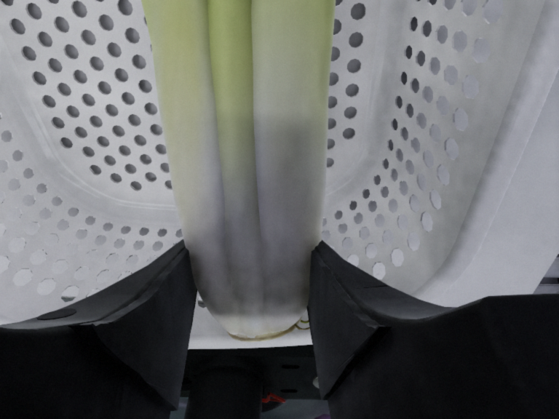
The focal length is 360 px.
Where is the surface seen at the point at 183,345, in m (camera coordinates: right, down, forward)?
(-0.033, 0.046, 0.122)

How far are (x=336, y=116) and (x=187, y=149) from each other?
4.36 inches

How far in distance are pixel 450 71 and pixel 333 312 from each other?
15.2 cm

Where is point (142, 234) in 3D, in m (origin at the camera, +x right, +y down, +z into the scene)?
(-0.096, 0.018, 0.248)

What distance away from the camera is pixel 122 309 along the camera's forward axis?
0.076m

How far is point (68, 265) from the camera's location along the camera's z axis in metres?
0.197

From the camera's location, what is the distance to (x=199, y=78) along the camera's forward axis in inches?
3.79

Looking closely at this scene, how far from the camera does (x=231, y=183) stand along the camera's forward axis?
10.8 cm

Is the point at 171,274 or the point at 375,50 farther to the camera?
the point at 375,50

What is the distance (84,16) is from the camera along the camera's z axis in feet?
0.558

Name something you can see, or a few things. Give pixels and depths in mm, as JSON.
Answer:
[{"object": "white plastic basket", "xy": [477, 172], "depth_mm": 122}]

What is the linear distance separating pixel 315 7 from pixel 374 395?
0.291ft

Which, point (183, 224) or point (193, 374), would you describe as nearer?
point (183, 224)

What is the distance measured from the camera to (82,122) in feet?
0.645

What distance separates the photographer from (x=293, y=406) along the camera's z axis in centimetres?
38.2

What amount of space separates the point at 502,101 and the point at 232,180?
86 millimetres

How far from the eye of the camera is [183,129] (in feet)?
0.335

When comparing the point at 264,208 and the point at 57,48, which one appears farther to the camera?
the point at 57,48
